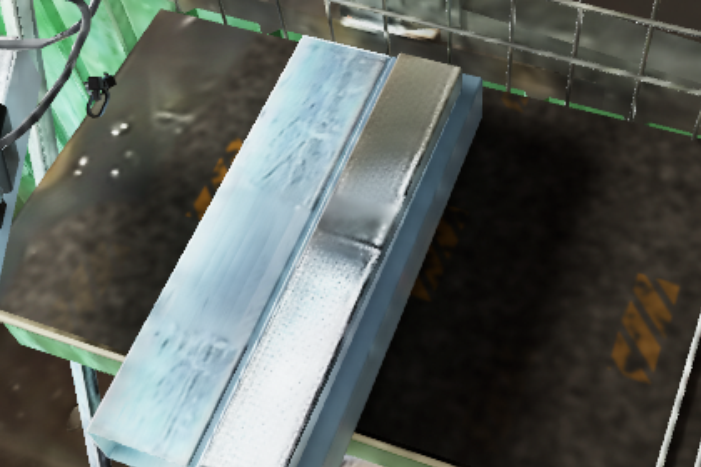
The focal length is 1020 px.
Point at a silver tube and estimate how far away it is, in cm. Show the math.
Pixel: (289, 416)
Opposite edges: (300, 257), (373, 290)
Span in the image = sqrt((373 - 300)^2 + (290 - 257)^2) = 80 px
Actual span ≈ 5.4 cm
Depth = focal length * actual span / span in the image = 1020 * 5.4 / 80 = 68.8 cm
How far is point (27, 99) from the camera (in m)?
0.762
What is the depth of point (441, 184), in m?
0.747
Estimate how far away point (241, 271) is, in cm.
71.1
